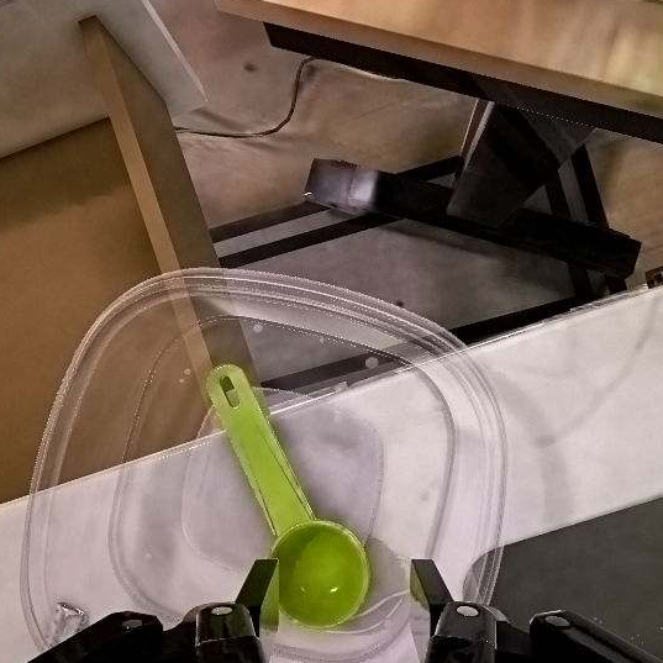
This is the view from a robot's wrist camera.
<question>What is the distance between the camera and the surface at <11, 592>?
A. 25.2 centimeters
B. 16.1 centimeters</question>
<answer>A</answer>
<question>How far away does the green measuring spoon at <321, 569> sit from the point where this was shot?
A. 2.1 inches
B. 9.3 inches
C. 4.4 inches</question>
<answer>B</answer>
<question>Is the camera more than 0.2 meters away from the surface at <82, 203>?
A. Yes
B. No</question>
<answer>A</answer>
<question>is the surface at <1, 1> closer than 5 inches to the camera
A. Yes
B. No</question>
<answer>B</answer>
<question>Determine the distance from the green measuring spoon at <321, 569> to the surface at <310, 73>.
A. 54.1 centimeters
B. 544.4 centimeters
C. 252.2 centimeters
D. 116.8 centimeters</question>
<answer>D</answer>
